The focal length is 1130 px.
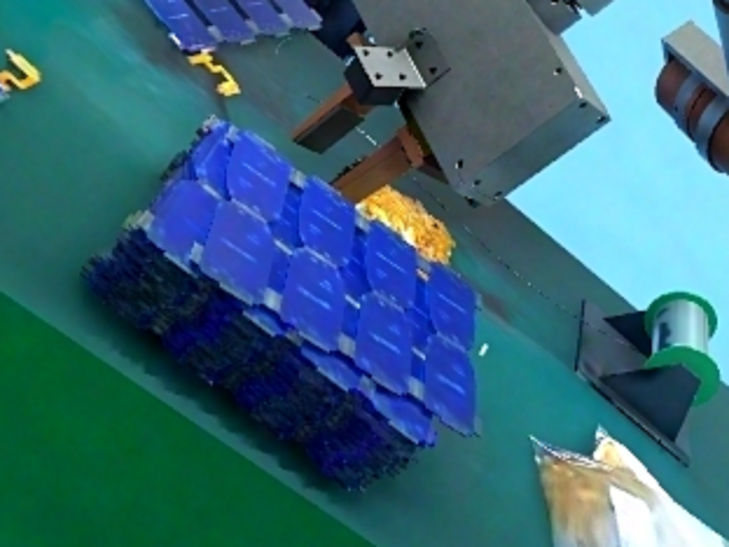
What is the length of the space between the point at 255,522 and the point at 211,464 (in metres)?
0.033

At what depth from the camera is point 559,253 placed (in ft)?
2.816

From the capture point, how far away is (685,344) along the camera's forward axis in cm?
75.9

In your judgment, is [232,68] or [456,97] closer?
[456,97]

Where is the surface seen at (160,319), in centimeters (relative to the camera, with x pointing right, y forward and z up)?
(-9.3, 52.6, -2.1)

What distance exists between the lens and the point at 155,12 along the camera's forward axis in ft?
2.259

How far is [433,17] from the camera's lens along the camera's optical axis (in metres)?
0.604

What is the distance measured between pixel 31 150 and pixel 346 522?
9.20 inches

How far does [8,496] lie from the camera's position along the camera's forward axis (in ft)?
1.428

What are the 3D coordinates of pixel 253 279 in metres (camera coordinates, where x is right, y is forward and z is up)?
(-0.049, 0.512, -0.003)

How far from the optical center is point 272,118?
2.327 feet

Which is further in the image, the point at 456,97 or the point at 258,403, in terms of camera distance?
the point at 456,97

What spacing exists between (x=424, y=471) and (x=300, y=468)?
86mm

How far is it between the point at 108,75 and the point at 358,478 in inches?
10.30

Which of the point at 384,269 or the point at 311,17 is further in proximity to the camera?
the point at 311,17

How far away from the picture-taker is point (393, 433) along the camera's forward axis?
523 mm

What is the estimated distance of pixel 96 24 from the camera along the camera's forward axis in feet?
2.130

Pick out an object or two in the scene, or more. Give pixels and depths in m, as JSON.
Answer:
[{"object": "reel stand", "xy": [681, 323], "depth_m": 0.780}]
